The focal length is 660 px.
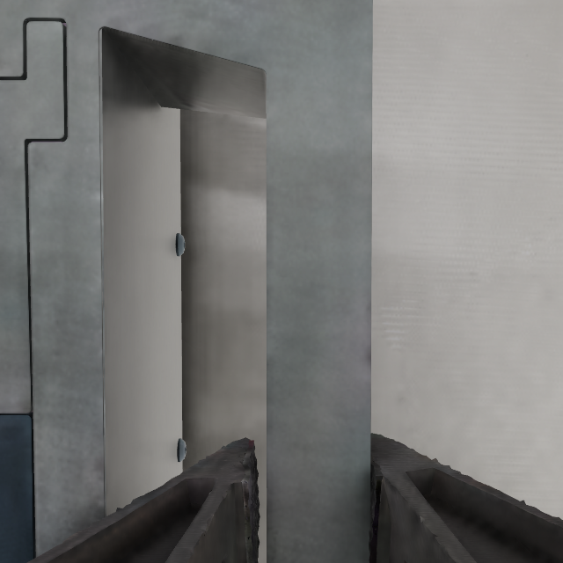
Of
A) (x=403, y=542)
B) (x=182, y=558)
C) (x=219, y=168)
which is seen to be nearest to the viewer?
(x=182, y=558)

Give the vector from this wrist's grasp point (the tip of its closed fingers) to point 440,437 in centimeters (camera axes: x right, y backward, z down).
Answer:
(3.9, -7.3, 0.7)

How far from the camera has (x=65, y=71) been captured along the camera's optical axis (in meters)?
0.091

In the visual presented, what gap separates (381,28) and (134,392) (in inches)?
4.70

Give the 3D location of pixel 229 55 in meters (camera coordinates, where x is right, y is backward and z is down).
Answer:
(-0.007, -0.090, -0.031)

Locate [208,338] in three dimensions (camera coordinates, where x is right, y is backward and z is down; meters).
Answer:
(-0.020, -0.179, 0.015)

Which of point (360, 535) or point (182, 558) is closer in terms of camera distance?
point (182, 558)

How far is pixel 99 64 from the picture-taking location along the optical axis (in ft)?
0.297

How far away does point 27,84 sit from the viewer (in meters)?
0.090

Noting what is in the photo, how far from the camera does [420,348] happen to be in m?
0.179

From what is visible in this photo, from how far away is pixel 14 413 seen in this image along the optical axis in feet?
0.304

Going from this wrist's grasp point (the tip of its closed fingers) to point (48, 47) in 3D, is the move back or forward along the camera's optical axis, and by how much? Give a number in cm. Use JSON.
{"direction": "back", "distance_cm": 1.7}

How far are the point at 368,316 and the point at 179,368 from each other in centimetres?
8.2

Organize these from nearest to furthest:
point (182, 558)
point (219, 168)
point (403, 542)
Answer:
1. point (182, 558)
2. point (403, 542)
3. point (219, 168)

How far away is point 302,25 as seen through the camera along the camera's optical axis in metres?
0.090

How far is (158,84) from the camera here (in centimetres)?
11.7

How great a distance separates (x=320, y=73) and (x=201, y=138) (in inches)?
3.59

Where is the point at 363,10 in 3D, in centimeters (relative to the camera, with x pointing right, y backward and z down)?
(1.1, -9.0, -3.7)

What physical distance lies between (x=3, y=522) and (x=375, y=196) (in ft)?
0.395

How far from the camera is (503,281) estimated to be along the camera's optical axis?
179mm

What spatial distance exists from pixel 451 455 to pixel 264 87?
0.121m

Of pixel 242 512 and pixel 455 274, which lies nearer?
pixel 242 512

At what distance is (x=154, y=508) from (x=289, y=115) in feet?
0.178

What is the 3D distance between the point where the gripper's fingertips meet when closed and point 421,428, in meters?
0.081

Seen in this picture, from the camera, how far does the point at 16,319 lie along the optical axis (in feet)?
0.300

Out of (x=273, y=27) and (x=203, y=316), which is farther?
(x=203, y=316)

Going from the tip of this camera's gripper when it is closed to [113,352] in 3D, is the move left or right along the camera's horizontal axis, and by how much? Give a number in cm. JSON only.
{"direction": "left", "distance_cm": 2.9}
